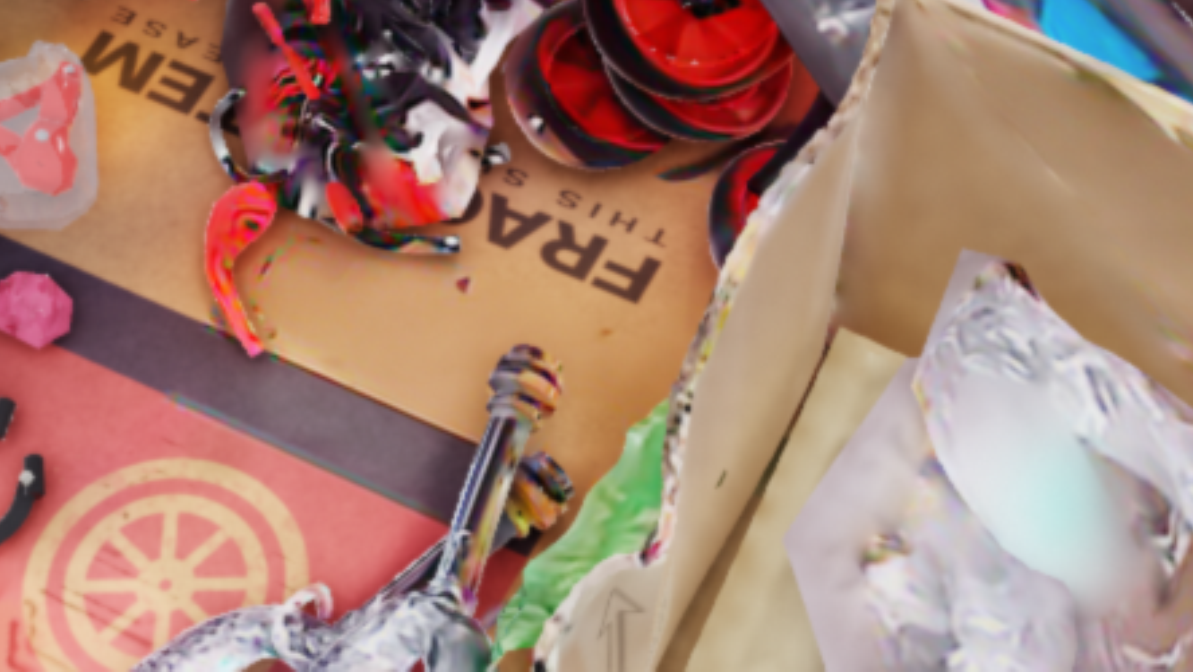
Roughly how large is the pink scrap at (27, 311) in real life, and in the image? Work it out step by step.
Actual size: about 4.4 cm
Edge pixels: (6, 333), (56, 283)
Apparent size = sqrt((56 - 6)^2 + (333 - 283)^2) = 71 px
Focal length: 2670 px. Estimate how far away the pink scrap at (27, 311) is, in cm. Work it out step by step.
Distance = focal length * actual size / apparent size = 2670 * 4.4 / 71 = 165.5 cm
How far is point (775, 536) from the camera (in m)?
1.469
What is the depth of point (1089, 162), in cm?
136.1
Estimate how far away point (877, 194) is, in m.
1.485
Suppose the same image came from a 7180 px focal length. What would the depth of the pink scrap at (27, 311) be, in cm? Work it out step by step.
Distance = focal length * actual size / apparent size = 7180 * 4.4 / 71 = 445.0 cm
